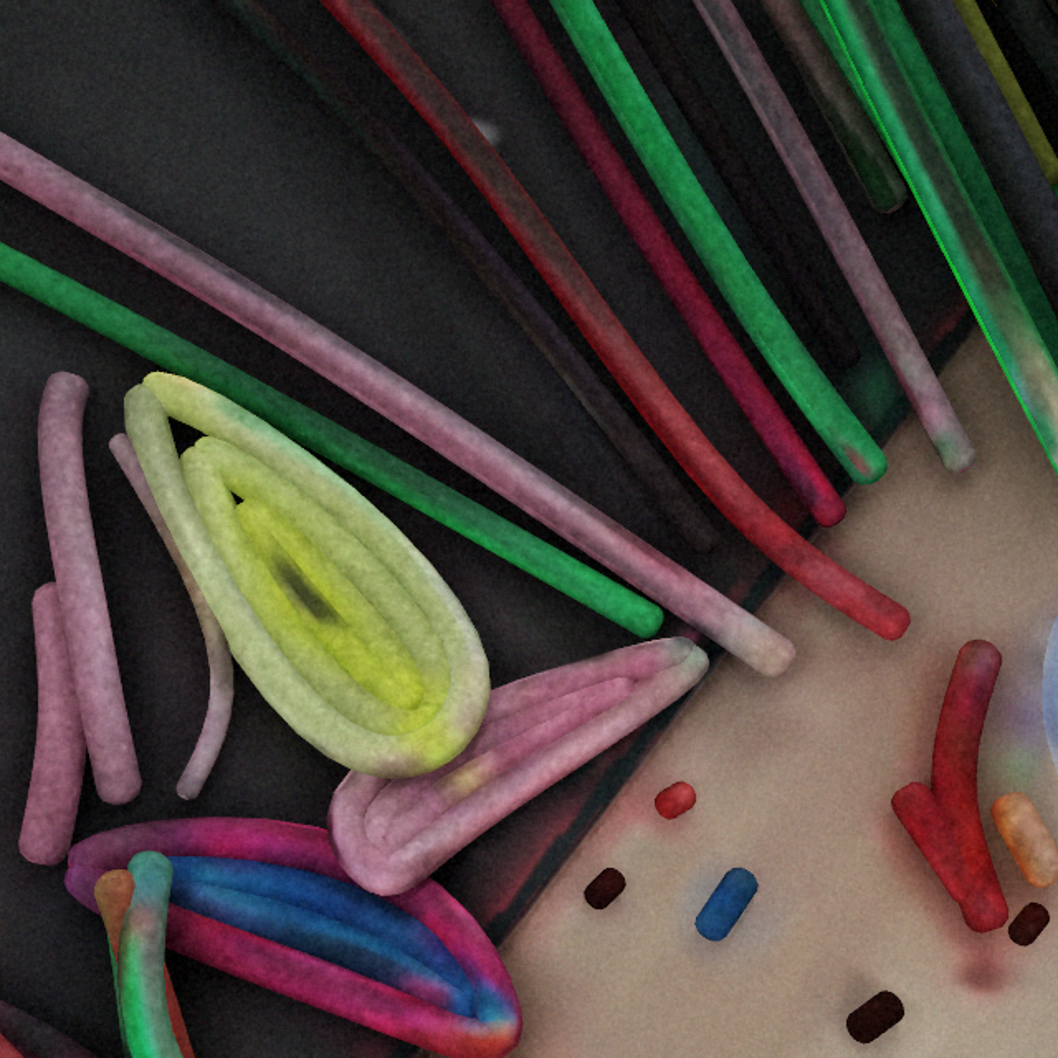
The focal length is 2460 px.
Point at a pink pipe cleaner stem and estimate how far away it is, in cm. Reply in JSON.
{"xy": [73, 531], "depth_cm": 33.4}
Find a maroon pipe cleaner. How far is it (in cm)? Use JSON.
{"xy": [749, 400], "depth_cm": 35.3}
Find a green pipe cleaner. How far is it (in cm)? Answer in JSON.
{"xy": [685, 189], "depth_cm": 36.0}
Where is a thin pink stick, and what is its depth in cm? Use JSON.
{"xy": [762, 645], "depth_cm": 34.1}
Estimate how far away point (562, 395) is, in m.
0.356
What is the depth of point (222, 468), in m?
0.342
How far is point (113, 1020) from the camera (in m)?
0.326
